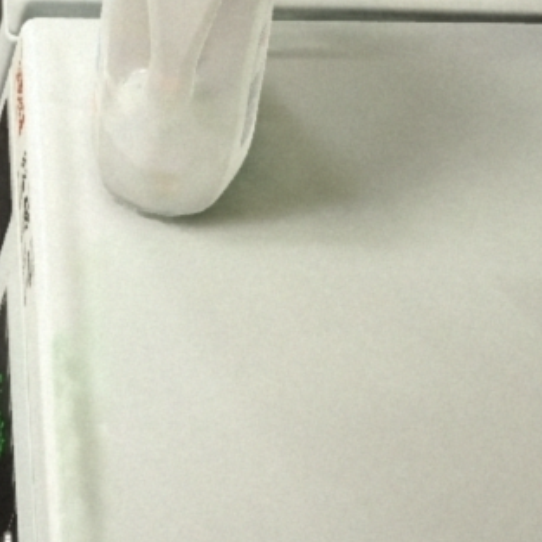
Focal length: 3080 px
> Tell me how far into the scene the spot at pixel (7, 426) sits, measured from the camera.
1.85 m
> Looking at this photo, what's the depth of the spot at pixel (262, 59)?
1.86 m
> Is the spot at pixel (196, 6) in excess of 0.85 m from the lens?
Yes
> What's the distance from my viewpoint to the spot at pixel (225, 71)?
1.82 m
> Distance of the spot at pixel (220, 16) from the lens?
1.80 m
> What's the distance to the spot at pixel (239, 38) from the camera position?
1.81 m
